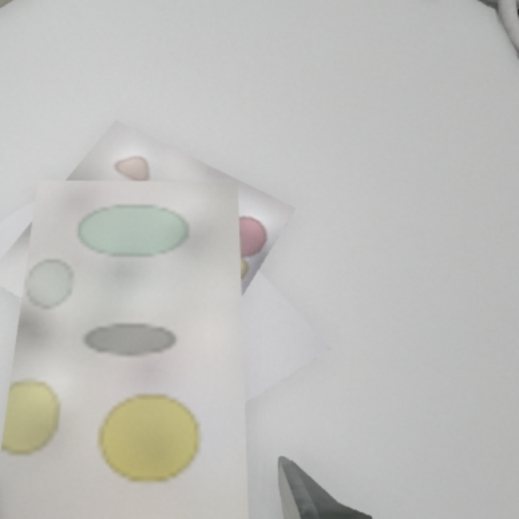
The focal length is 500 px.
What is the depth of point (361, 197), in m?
0.185
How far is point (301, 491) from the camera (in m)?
0.110
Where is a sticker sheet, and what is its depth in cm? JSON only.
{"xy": [96, 503], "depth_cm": 14.0}
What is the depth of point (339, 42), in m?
0.213
